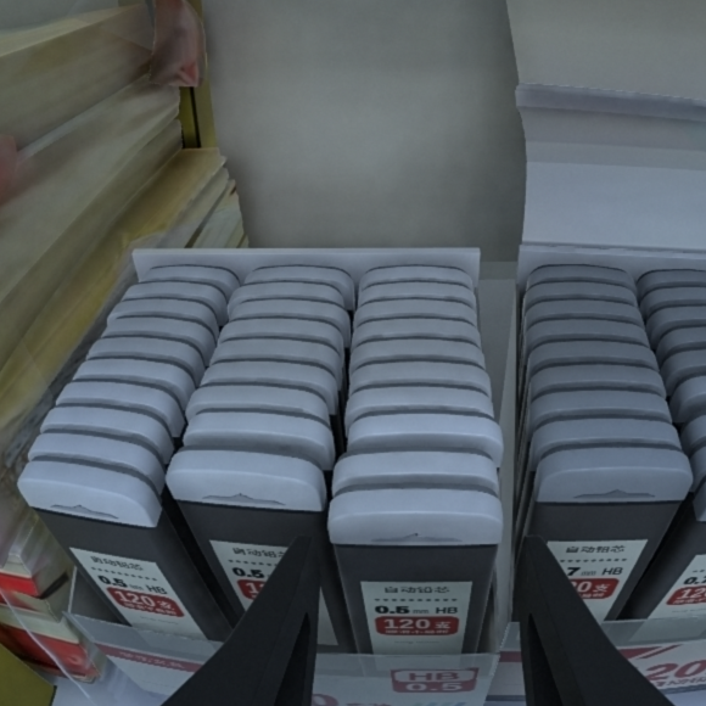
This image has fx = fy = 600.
distance from point (158, 24) to the pencil lead case seen at (390, 531)? (Unit: m) Roughly is fine. Number only.
0.24
Please tell me the depth of the pencil lead case seen at (390, 531) as seen from the camera. (Unit: m) Roughly is fine. Number only.
0.11
Which is farther out, point (485, 386) or point (549, 124)?
point (549, 124)
ok so point (620, 520) and point (325, 275), which one is further away from the camera in this shot
point (325, 275)
Point (447, 616) or point (158, 24): which one is farther away from the camera?
point (158, 24)
Calculate the distance from point (620, 520) to point (447, 616). (Unit: m) Roughly is fine. Number only.
0.05
